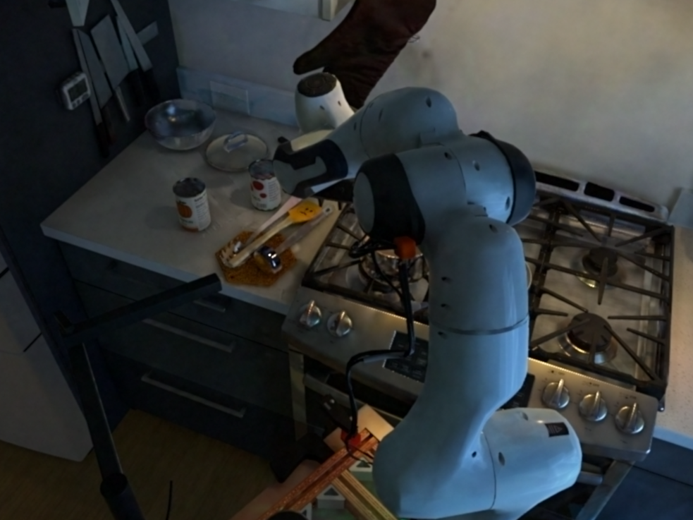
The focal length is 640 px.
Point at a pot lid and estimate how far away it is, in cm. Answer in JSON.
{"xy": [247, 147], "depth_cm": 178.8}
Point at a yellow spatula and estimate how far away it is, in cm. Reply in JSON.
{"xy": [305, 211], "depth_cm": 162.5}
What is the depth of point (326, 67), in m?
1.345
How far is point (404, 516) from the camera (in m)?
0.734
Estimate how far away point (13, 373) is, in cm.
173.6
